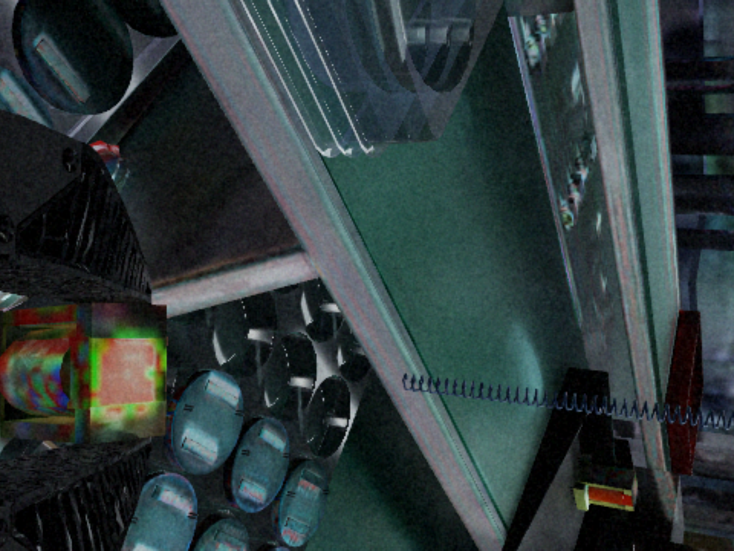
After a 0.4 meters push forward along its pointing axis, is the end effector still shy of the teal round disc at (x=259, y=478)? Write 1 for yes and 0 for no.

0

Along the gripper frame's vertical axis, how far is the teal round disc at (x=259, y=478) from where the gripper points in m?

Estimate: 0.078 meters down.

